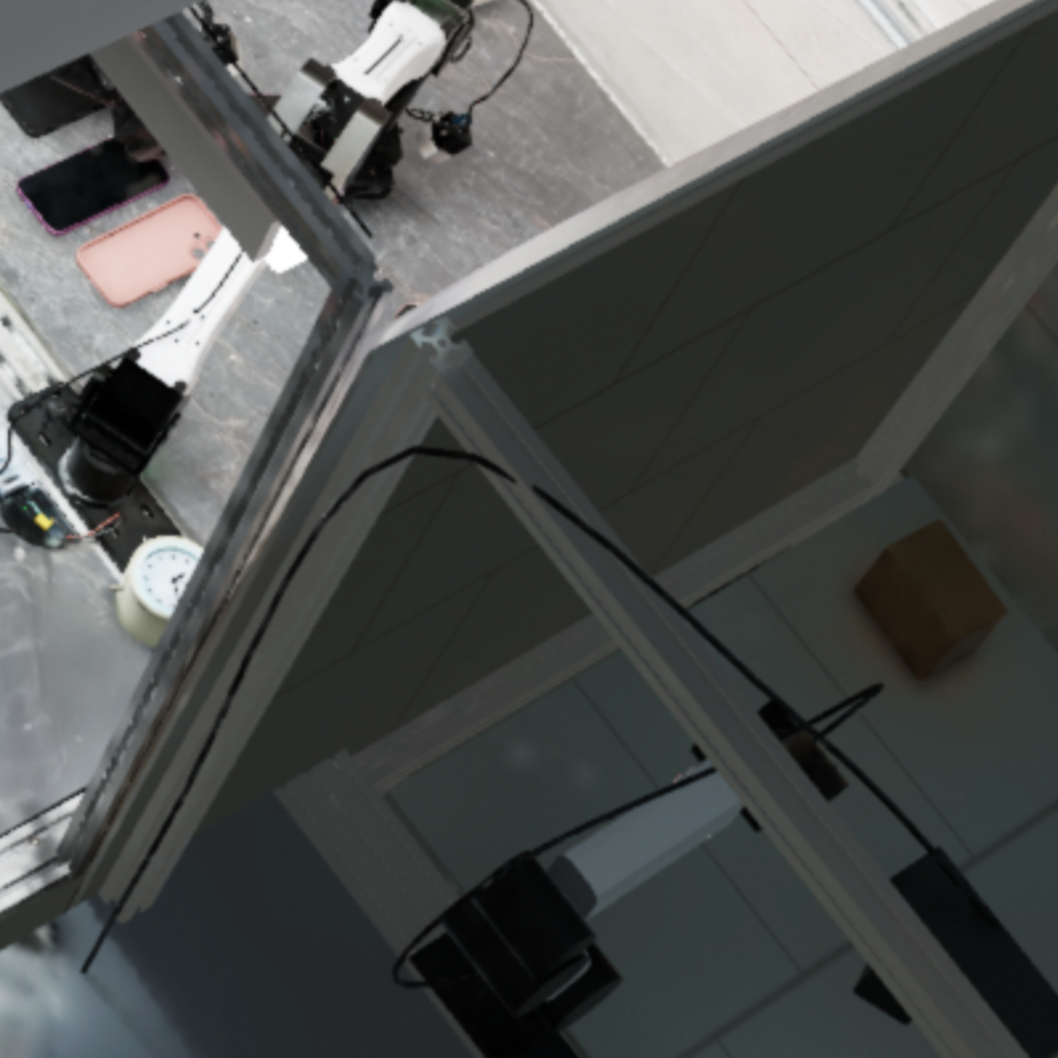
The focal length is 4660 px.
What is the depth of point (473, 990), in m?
4.25
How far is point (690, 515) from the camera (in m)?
4.50
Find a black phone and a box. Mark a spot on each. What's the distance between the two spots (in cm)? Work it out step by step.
Black phone: pixel (88, 171), depth: about 456.4 cm
Box: pixel (897, 589), depth: about 456.8 cm
Gap across the image: about 89.3 cm
Depth gap = 456.8 - 456.4 = 0.4 cm
Distance = sqrt(gap across the image^2 + depth gap^2) = sqrt(89.3^2 + 0.4^2) = 89.3 cm
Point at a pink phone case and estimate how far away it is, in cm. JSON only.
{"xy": [152, 255], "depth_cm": 454.6}
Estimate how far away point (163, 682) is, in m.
3.89
